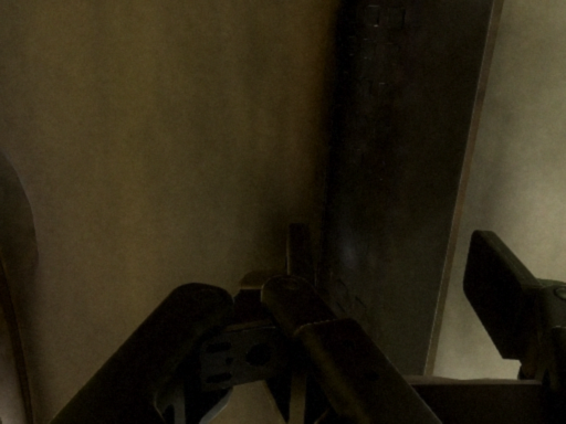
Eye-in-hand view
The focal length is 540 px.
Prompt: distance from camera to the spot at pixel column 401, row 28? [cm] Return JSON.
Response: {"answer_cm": 14.7}

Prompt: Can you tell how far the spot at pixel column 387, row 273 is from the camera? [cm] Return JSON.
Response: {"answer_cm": 16.9}

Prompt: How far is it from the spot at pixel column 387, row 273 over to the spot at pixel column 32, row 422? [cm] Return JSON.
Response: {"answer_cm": 15.8}

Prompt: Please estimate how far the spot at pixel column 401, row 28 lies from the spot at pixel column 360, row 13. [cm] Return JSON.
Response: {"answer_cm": 2.4}

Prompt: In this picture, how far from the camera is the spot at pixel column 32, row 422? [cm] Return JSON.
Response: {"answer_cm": 21.9}

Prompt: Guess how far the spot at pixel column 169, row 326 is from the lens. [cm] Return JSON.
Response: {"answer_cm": 10.4}

